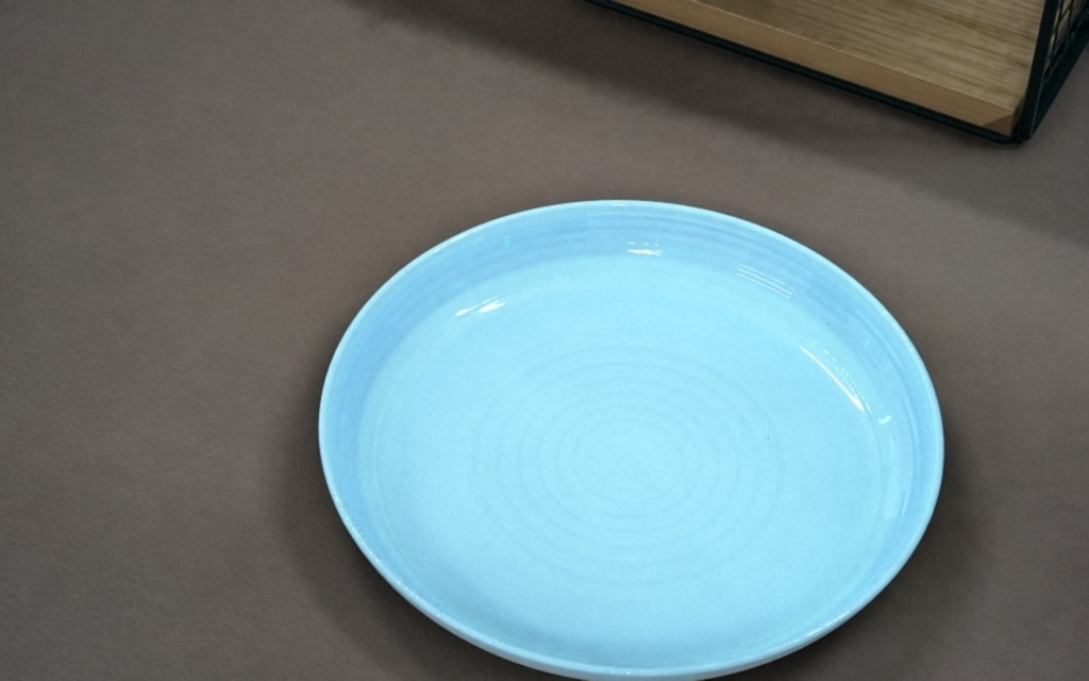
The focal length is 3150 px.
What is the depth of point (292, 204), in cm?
102.5
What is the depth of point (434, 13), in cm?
109.0
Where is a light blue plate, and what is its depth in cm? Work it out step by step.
Position in the image: (554, 407)
Edge pixels: (319, 440), (944, 440)
Apparent span = 944 - 319 = 625 px
Physical span ~ 18.7 cm
Distance = focal length * physical span / apparent span = 3150 * 18.7 / 625 = 94.2 cm
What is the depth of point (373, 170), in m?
1.037
